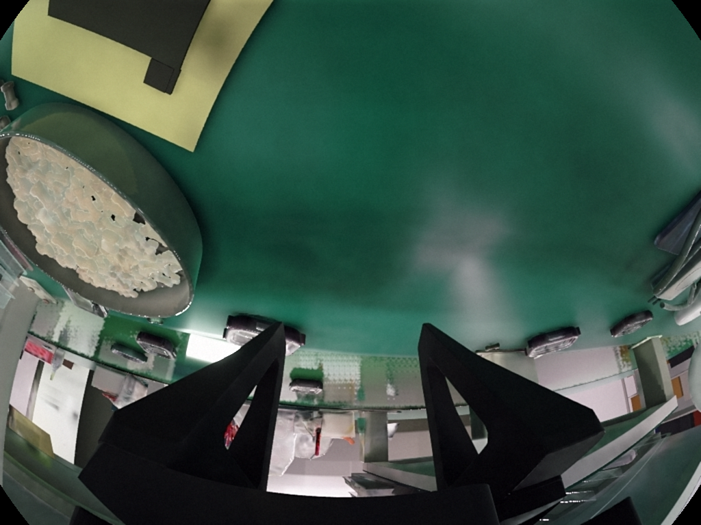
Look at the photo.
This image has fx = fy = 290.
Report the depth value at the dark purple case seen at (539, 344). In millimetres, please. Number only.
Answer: 187
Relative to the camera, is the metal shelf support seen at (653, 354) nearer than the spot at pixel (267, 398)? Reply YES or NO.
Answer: NO.
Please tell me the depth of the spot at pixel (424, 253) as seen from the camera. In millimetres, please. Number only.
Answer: 109
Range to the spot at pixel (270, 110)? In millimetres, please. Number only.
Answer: 62
